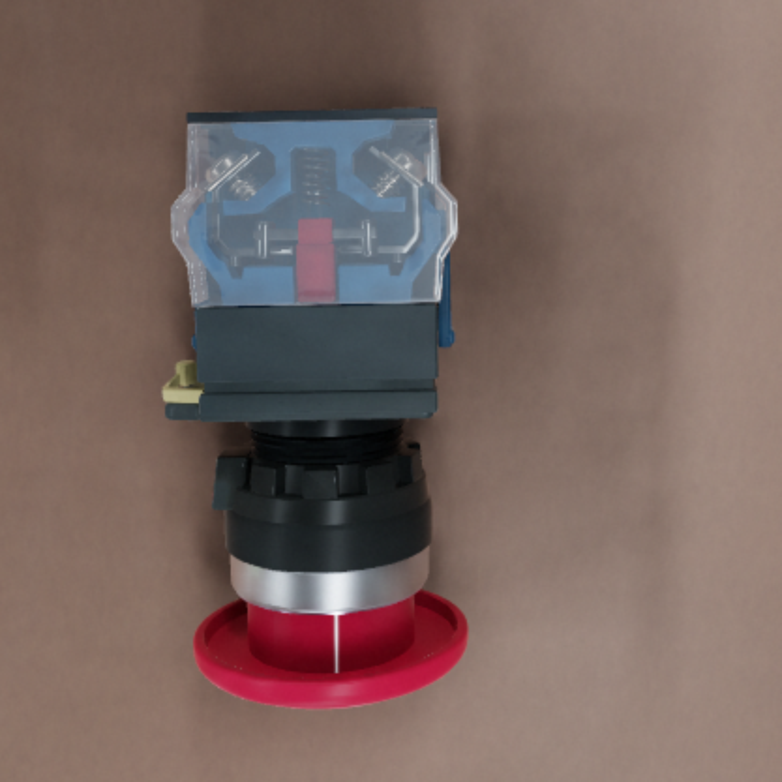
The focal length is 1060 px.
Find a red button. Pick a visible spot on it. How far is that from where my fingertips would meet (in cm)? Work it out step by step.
Where the fingertips would meet: at (373, 672), depth ≈ 9.2 cm
Red button: at (345, 516), depth ≈ 13.8 cm
Forward = object depth - fingertip depth = 13.8 - 9.2 = 4.6 cm
Right of the fingertips ≈ -0.5 cm
Down from the fingertips ≈ -0.2 cm
Straight-line distance = √(forward² + right² + down²) = √(4.6² + (-0.5)² + (-0.2)²) = 4.6 cm
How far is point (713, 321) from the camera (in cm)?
16.7
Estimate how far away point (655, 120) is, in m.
0.164
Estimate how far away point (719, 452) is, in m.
0.169
